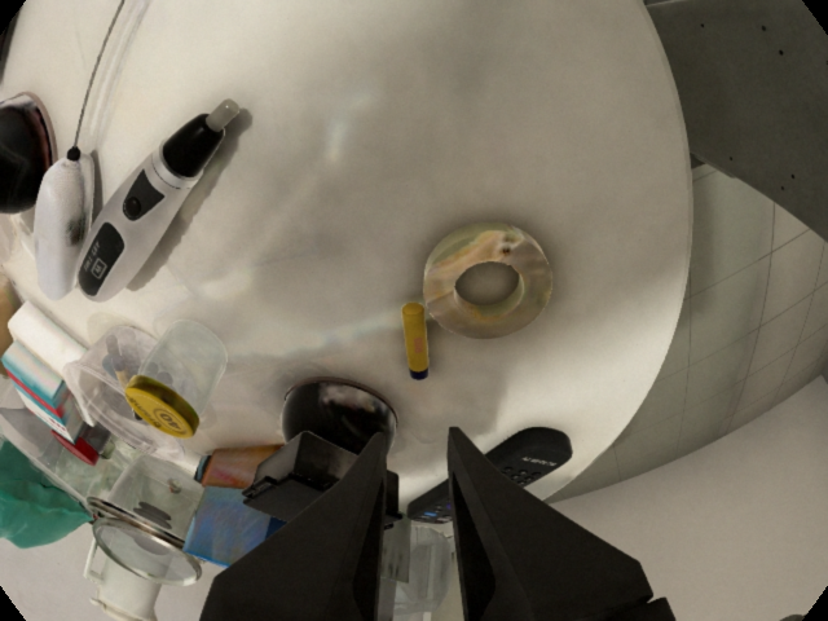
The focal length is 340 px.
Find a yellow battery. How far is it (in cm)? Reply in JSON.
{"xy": [417, 360], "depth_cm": 15.2}
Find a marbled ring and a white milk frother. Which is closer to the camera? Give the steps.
Marbled ring: at (534, 285), depth: about 12.4 cm
White milk frother: at (70, 208), depth: about 9.2 cm
Compare the depths: 9.2 < 12.4
Answer: white milk frother
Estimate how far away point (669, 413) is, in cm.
144.1
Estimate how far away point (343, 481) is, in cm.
7.2
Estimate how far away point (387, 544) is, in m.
0.275
